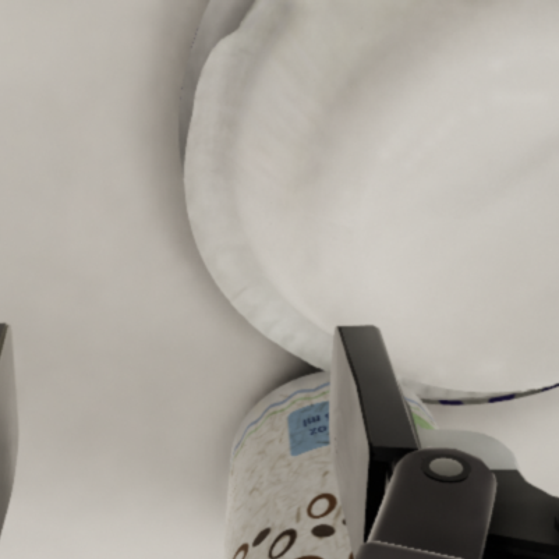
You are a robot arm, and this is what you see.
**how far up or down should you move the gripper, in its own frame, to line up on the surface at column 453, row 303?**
Down 0.029 metres

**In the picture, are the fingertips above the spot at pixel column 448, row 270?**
Nope

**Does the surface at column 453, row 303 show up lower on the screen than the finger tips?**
Nope

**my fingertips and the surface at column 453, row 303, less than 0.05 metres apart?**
Nope

